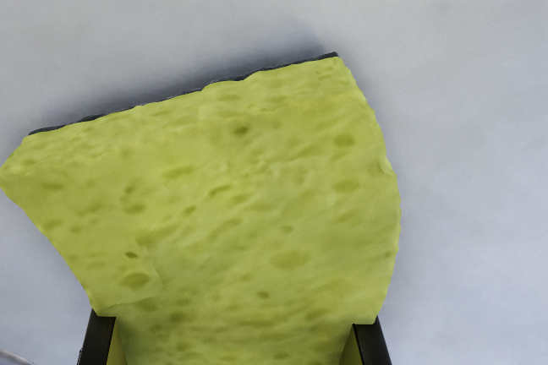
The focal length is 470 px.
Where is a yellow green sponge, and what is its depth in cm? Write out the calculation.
Pixel: (202, 261)
Opposite edges: (76, 277), (398, 188)
Apparent span = √((398 - 76)² + (277 - 188)²) = 334 px
Physical span ≈ 6.9 cm
Distance = focal length × physical span / apparent span = 470 × 6.9 / 334 = 9.7 cm
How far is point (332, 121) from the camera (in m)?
0.079
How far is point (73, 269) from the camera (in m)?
0.101
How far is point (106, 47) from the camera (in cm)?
10.6
